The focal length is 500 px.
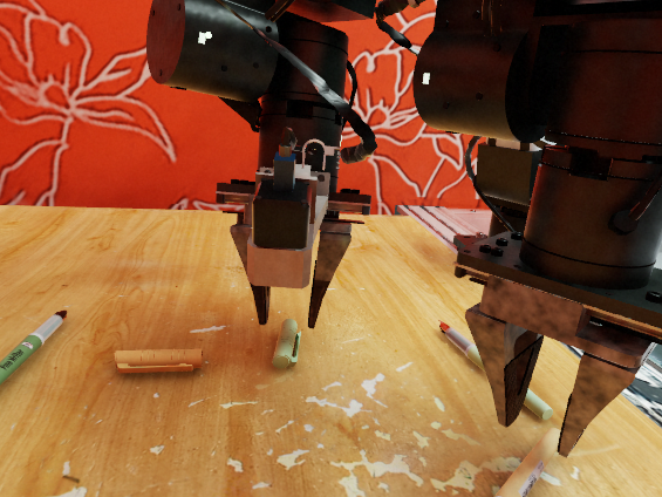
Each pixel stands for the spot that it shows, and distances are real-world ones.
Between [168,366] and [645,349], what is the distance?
0.897 feet

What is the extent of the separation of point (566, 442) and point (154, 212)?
2.013ft

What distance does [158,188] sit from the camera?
0.811 m

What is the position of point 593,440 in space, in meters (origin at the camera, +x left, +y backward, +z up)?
(-0.161, -0.299, -0.118)

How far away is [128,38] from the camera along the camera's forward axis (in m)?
0.738

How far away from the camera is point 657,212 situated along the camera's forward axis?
20.2 centimetres

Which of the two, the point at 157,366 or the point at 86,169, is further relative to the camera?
the point at 86,169

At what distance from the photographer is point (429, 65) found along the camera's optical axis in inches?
10.20

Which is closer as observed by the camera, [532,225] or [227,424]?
[532,225]

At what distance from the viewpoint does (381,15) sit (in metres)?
0.275

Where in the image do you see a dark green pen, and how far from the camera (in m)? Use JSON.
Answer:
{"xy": [6, 366], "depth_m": 0.313}

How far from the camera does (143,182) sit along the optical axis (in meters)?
0.804

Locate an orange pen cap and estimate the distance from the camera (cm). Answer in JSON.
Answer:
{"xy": [181, 358], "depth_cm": 33.6}

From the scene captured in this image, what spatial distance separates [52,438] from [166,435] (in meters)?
0.060

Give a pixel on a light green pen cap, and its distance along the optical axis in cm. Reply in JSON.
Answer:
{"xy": [286, 356], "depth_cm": 34.6}

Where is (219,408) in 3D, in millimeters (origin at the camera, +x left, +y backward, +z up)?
(69, -303, -99)

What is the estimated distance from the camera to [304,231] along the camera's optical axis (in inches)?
9.88

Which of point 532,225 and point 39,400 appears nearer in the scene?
point 532,225

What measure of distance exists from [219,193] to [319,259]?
77 mm

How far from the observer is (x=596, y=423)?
31.5 centimetres
